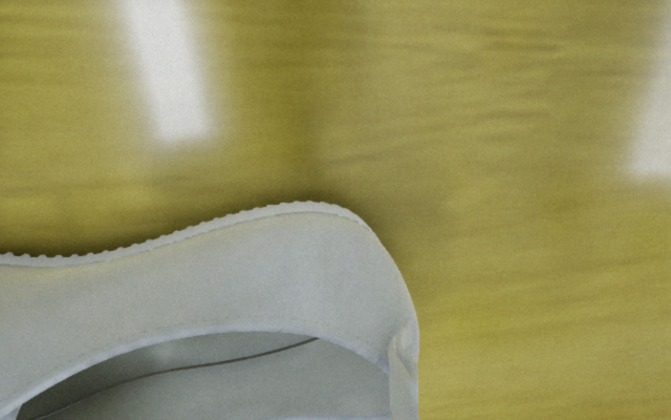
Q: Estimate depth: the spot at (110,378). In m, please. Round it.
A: 0.19 metres.
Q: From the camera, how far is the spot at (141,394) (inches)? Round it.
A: 7 inches.
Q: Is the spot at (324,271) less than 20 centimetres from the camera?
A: Yes.
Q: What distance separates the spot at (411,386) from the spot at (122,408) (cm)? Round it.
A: 12 centimetres.
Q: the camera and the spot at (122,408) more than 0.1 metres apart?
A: Yes.
